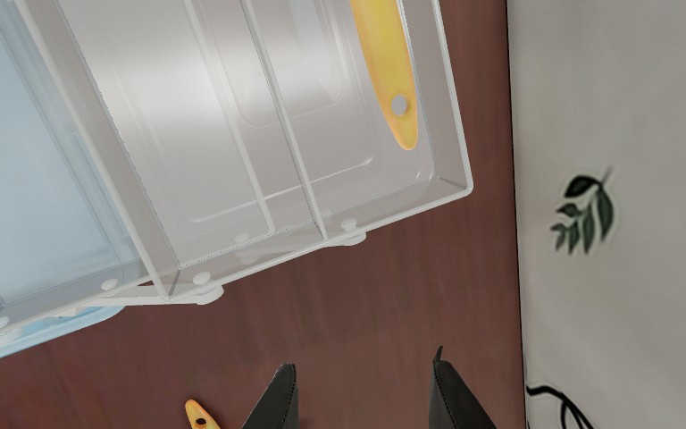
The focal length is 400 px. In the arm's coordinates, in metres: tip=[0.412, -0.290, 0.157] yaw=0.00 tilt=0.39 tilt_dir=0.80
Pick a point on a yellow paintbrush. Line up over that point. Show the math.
Yellow paintbrush: pixel (389, 34)
Where the gripper would land: (302, 240)
Error right in the image ≈ 0.026 m
Error up in the image ≈ 0.089 m
Image right, in the arm's axes = (cos(yaw), sin(yaw)) = (cos(0.00), sin(0.00)) = (1.000, 0.000)
Image up, in the arm's axes = (-sin(yaw), cos(yaw)) = (0.000, 1.000)
Move = error right × image right + error up × image up = 0.026 × (1.000, 0.000) + 0.089 × (0.000, 1.000) = (0.026, 0.089) m
New position = tip + move = (0.412, -0.290) + (0.026, 0.089) = (0.438, -0.201) m
Length of the move = √(0.026² + 0.089²) = 0.093 m
Already lined up (within 0.02 m)? 0.093 ≥ 0.02, so no
